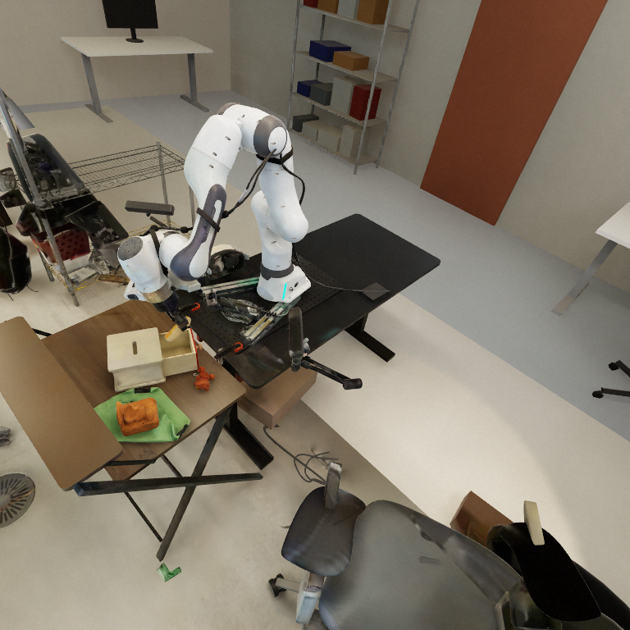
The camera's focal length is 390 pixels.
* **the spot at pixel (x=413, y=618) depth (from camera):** 1.04 metres.
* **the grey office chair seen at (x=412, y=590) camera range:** 1.10 metres.
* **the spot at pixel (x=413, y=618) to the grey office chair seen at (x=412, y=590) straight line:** 0.07 metres.
